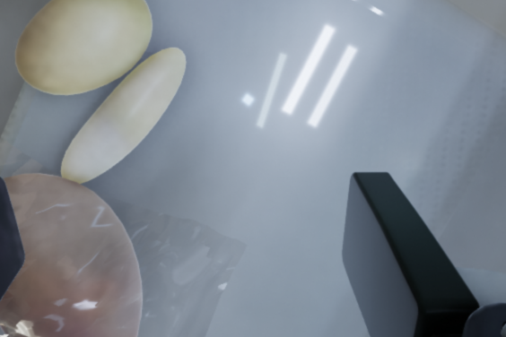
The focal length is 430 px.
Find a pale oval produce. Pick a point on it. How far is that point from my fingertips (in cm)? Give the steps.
Where the fingertips would meet: pixel (185, 197), depth ≈ 9.4 cm
Pale oval produce: pixel (83, 35), depth ≈ 13.8 cm
Ahead = object depth - fingertip depth = 13.8 - 9.4 = 4.4 cm
Right of the fingertips ≈ -3.8 cm
Down from the fingertips ≈ -4.8 cm
Straight-line distance = √(ahead² + right² + down²) = √(4.4² + (-3.8)² + (-4.8)²) = 7.5 cm
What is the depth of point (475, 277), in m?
0.058
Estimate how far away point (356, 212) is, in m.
0.079
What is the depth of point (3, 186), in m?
0.083
